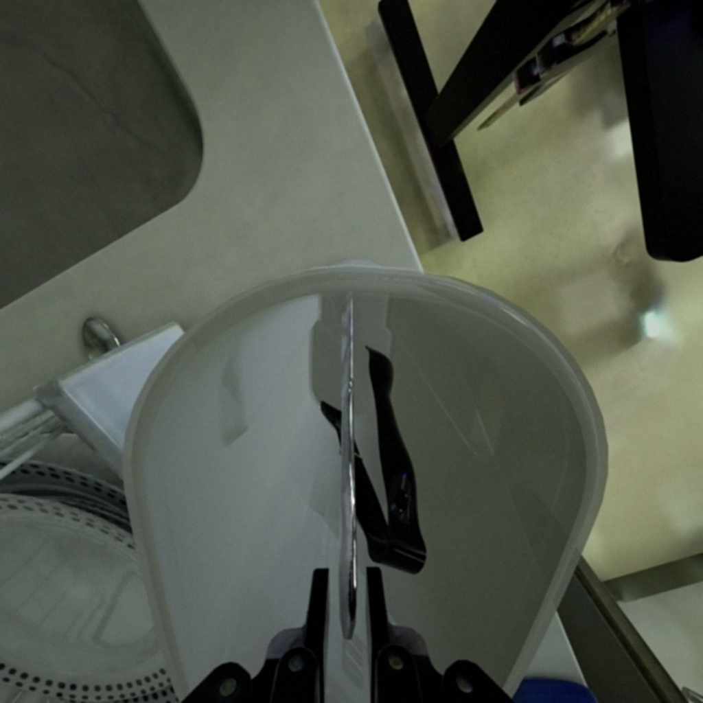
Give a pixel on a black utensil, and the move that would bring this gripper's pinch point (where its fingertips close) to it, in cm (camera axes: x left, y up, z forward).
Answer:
(405, 532), offset (-2.6, 2.2, 0.4)

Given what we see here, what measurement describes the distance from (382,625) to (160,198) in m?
0.427

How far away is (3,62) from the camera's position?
31.0 cm

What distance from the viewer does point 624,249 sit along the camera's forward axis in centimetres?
104.3

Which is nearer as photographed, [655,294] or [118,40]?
[118,40]

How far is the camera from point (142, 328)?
0.261 meters

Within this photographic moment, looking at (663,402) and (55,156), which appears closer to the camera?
(55,156)

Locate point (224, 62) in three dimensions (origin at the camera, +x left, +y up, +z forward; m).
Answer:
(0.083, 0.188, 0.199)

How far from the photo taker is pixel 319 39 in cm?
19.5

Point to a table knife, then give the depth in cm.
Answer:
(348, 513), 15.1 cm

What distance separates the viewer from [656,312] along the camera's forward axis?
111.9cm

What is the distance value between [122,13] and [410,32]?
765 millimetres

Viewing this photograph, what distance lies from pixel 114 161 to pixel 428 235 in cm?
88.3

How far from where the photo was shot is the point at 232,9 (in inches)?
7.47

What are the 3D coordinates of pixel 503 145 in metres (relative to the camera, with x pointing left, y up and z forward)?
(-0.466, 0.632, 0.936)

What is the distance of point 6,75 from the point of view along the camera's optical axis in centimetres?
31.4

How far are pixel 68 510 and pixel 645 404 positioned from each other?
5.750ft

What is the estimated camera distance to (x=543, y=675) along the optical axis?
0.445 m

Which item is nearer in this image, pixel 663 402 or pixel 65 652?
pixel 65 652
